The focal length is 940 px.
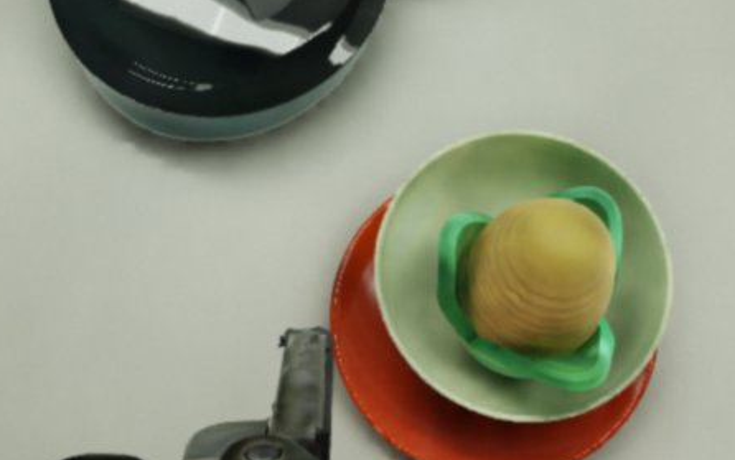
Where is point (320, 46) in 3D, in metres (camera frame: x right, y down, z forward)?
(-0.015, -0.057, 0.291)

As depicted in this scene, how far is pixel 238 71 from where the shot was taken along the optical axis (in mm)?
286

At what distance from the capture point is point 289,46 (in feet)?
0.945

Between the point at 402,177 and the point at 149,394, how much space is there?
0.108 metres

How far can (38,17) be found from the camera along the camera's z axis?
12.85 inches

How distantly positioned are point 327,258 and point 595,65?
0.114 metres

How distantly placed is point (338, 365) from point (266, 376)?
2.6 cm

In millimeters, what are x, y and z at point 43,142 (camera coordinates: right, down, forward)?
(-111, -30, 315)

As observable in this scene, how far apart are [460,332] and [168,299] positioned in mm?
100

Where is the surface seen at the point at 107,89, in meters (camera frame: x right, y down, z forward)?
(-0.085, -0.046, 0.300)

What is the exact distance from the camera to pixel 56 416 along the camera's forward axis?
29.4 centimetres

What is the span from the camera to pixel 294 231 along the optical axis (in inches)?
12.19

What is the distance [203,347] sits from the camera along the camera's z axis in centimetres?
30.0

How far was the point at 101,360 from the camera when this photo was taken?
29.8 cm

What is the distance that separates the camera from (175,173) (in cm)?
31.4

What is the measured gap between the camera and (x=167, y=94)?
0.944 feet
